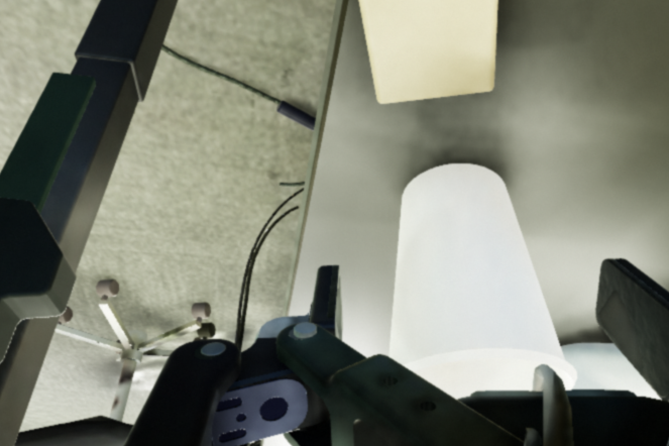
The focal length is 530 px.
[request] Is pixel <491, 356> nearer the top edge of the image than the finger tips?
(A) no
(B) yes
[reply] A
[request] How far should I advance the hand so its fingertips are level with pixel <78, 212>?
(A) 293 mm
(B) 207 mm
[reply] B
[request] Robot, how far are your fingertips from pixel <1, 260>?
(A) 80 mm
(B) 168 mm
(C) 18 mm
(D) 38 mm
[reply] B
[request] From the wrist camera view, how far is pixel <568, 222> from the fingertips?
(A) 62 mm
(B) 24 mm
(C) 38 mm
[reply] A
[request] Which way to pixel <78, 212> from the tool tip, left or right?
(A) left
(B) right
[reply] A
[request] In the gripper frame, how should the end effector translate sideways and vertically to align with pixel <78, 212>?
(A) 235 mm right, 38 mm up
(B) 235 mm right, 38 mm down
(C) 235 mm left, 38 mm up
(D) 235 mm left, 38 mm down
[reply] D
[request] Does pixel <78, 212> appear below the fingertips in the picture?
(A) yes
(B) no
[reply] B
